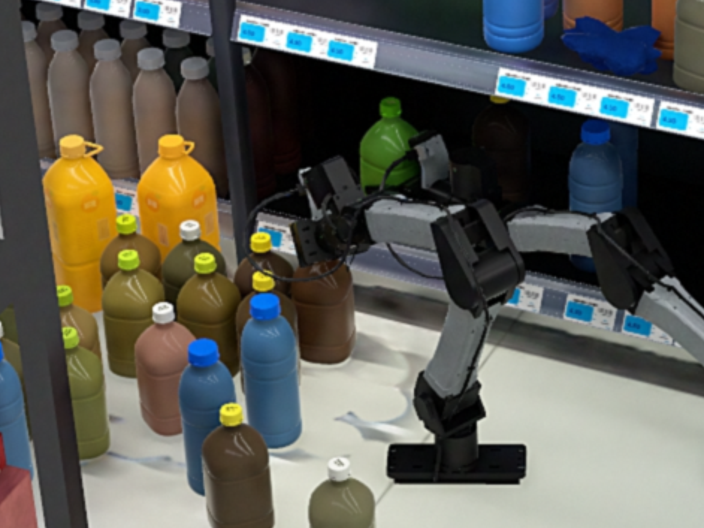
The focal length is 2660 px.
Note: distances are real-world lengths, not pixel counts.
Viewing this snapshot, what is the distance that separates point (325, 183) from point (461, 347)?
0.33 meters

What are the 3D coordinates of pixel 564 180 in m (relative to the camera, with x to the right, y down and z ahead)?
(0.341, -0.135, 4.269)

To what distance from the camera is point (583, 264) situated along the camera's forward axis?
4028mm

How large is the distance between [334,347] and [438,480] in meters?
0.33

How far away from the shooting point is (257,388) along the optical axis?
3830mm

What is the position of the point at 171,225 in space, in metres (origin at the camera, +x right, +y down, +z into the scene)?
(-0.277, -0.060, 4.090)

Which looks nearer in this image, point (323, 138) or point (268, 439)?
point (268, 439)

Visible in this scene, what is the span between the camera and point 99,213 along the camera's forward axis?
4.12m

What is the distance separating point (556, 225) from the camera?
12.710 ft

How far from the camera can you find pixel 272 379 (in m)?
3.82

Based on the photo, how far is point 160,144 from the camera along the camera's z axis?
406.8cm

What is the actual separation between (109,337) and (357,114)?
27.32 inches

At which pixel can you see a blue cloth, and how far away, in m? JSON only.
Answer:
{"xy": [609, 47], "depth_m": 3.764}

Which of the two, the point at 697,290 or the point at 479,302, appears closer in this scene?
the point at 479,302

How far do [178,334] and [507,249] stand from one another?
0.56 meters

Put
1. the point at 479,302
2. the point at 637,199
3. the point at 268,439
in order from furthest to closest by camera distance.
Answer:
the point at 637,199
the point at 268,439
the point at 479,302

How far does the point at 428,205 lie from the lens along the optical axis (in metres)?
3.64

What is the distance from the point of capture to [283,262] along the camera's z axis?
402.4 cm
